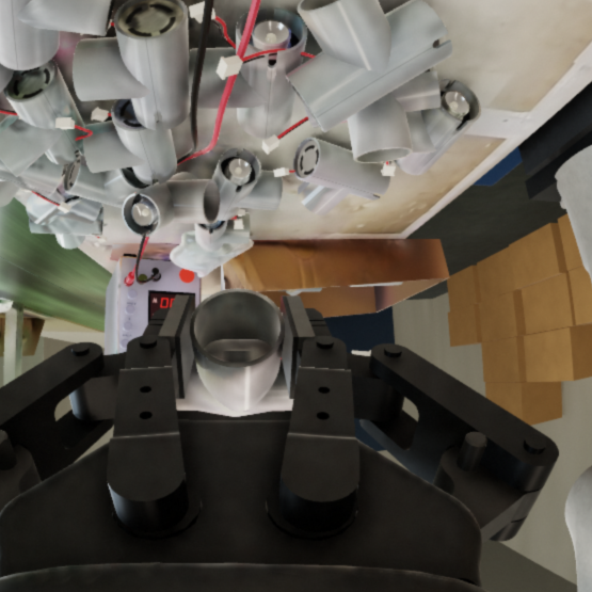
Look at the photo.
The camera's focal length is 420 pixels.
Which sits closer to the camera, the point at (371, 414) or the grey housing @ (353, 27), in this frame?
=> the point at (371, 414)
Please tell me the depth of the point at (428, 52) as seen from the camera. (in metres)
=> 0.156 m
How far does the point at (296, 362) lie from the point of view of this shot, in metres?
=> 0.126 m
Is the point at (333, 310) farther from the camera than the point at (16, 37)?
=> yes
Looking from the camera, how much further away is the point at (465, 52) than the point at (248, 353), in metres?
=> 0.035 m
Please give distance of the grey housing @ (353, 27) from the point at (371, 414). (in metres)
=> 0.141 m
